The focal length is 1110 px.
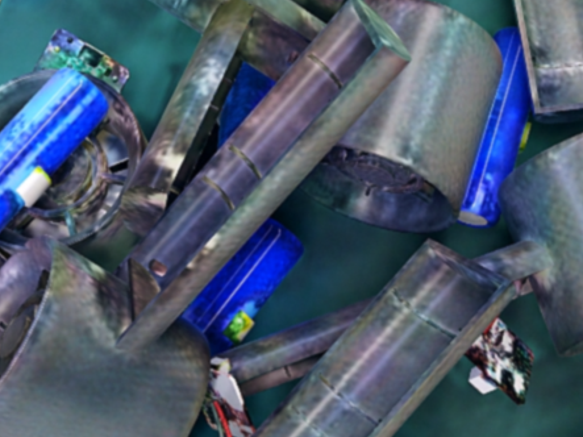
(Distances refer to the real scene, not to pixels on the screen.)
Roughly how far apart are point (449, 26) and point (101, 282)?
0.12m

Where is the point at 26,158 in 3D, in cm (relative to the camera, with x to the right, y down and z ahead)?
(-6.9, -1.6, 28.4)

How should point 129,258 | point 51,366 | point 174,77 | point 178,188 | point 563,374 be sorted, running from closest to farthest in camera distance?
1. point 51,366
2. point 129,258
3. point 178,188
4. point 563,374
5. point 174,77

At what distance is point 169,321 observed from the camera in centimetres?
27.0

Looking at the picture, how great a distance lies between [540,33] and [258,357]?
0.14 metres

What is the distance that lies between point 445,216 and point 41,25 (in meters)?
0.15

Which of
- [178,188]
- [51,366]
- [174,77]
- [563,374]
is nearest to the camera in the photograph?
[51,366]

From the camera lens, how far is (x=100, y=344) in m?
0.27

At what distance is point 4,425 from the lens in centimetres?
26.2

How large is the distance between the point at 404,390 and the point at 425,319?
0.070 ft

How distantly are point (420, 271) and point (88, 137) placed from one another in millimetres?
99

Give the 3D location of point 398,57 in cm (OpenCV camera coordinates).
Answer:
(2.3, -3.5, 24.0)

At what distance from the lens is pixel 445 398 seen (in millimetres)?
333

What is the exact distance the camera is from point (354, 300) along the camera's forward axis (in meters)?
0.34

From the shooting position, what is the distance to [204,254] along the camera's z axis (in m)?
0.26

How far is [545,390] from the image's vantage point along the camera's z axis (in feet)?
1.09

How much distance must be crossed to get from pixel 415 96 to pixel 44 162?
3.99 inches

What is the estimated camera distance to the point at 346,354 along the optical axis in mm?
296

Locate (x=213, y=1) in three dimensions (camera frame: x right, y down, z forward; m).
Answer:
(-0.022, -0.061, 0.315)

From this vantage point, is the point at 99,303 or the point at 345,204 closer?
the point at 99,303

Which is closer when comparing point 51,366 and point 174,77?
point 51,366

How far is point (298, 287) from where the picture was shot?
0.34 m

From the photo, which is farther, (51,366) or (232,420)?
(232,420)
